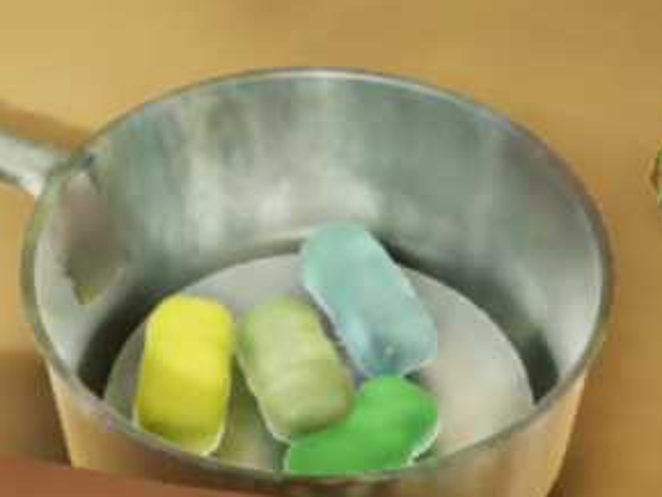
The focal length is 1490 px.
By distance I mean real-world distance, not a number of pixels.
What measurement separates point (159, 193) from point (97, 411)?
4.9 centimetres

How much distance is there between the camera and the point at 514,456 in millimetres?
156

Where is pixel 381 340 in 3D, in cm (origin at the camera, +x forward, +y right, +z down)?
(18.3, 0.6, 1.1)

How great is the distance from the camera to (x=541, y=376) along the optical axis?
192mm

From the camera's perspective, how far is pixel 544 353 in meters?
0.19

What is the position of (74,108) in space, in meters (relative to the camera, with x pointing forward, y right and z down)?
(0.231, -0.038, -0.021)

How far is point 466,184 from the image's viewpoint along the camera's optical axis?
19.6 centimetres

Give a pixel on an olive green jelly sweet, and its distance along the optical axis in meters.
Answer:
[314, 388], 0.174 meters

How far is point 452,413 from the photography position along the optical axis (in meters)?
0.19

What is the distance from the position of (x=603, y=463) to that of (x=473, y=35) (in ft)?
0.29

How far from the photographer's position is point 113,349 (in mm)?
195

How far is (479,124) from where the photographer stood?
18.9 centimetres

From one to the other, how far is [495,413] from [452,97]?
40mm

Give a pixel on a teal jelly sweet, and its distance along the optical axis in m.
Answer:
(406, 342), 0.183 m

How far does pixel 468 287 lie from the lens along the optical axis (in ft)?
0.67

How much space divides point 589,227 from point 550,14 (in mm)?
87
